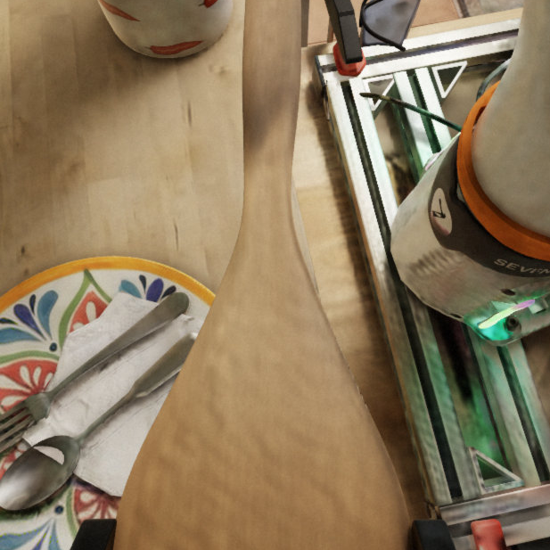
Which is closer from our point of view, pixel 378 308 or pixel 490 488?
pixel 490 488

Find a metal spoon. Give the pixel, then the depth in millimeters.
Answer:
(25, 485), 362 millimeters

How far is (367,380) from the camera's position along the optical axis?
0.458 metres

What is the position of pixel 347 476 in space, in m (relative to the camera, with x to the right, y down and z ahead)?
(0.016, 0.046, 0.107)

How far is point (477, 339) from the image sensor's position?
0.436m

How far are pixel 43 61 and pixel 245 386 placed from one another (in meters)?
0.504

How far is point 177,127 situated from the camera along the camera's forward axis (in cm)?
46.4

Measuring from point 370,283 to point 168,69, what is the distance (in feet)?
0.991

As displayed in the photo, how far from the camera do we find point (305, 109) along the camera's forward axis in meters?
0.541

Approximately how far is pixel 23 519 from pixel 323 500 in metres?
0.352

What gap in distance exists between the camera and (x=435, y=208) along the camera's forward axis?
337 mm

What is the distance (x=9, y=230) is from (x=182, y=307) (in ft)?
0.609

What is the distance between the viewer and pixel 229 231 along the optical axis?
433 millimetres

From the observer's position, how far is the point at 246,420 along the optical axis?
111mm

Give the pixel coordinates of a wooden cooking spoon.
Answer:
(275,441)

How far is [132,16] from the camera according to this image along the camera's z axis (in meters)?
0.433

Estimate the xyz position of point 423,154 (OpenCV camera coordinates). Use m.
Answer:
(0.153, -0.124, 0.484)

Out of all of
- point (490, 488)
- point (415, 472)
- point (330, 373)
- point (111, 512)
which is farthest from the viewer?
point (415, 472)

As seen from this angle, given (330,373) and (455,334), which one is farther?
(455,334)

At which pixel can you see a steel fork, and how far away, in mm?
[180,301], 396 mm
